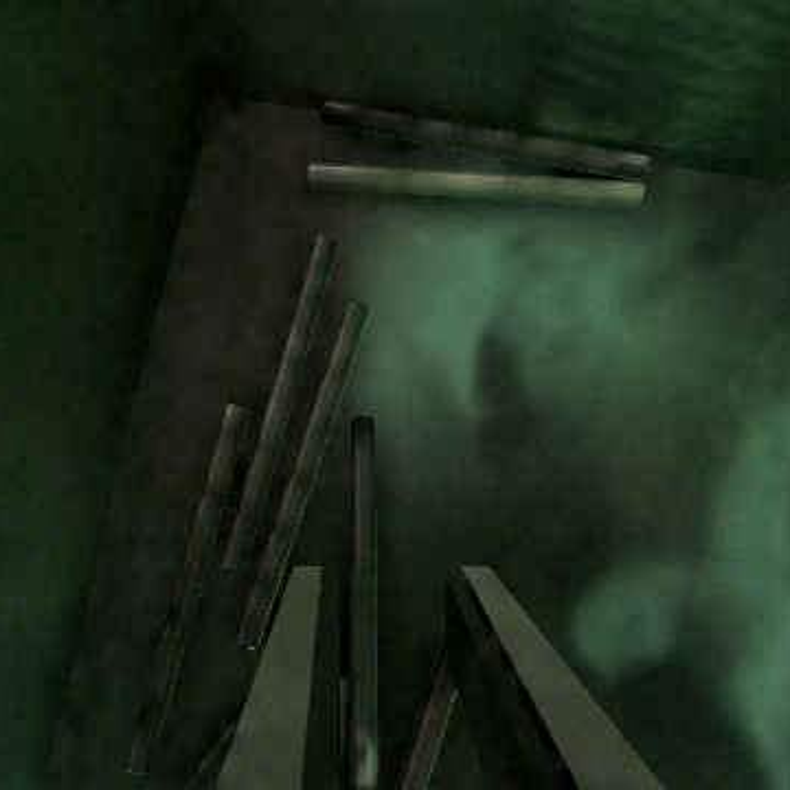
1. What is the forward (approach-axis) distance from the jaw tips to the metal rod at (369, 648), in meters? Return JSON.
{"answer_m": 0.041}
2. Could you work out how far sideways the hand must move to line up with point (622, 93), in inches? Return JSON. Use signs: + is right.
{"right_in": 2.3}
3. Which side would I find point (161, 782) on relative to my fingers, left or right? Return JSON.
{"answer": "left"}
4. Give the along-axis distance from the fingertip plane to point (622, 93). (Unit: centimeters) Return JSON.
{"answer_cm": 5.7}
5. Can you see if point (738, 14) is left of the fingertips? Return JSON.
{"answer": false}
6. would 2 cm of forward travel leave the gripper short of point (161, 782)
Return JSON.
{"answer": true}
